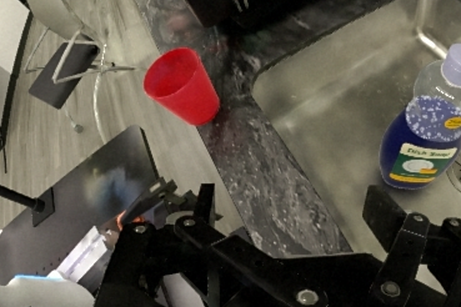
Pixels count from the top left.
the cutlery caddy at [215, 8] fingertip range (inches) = 13
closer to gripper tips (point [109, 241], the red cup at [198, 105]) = red cup at [198, 105]
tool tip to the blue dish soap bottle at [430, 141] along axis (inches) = 4
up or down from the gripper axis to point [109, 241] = down
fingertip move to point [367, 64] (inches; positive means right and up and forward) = [8, 3, 15]
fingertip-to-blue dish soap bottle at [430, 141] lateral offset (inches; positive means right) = 7
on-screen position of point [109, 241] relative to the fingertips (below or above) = below
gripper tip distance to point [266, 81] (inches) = 11
